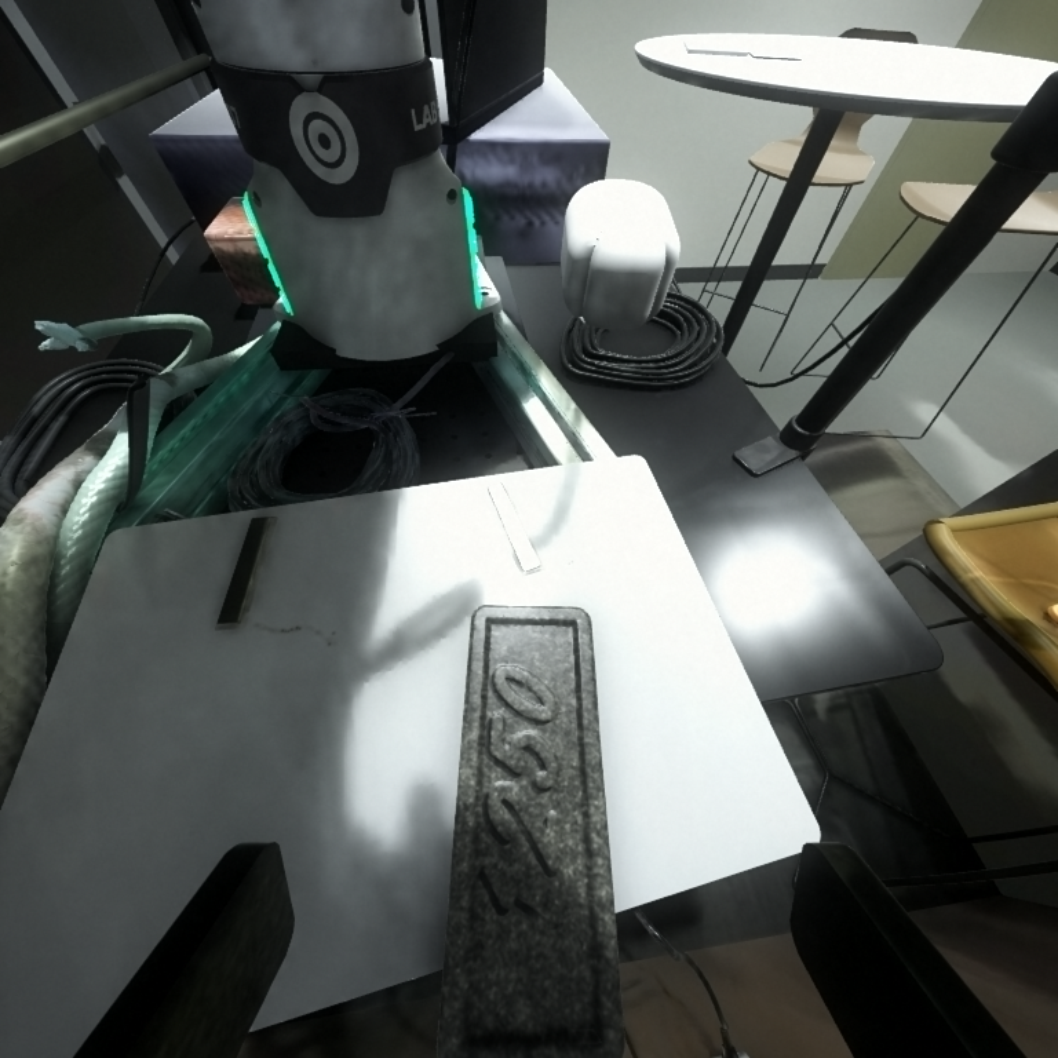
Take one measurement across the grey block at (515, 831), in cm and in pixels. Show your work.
Physical size ≈ 5.0 cm
Opposite edges: (453, 831), (608, 831)
Size in pixels = 608 - 453 = 155 px
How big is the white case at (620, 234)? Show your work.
Physical size ≈ 15.1 cm
Opposite edges: (620, 180), (620, 330)
Size in pixels = 330 - 180 = 150 px
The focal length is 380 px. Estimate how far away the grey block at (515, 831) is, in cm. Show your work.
Distance = focal length * physical size / size in pixels = 380 * 5.0 / 155 = 12.3 cm
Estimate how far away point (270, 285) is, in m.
0.40
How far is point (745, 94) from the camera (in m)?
0.79
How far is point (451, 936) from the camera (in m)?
0.11
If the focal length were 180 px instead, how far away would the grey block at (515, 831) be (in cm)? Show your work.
Distance = focal length * physical size / size in pixels = 180 * 5.0 / 155 = 5.8 cm
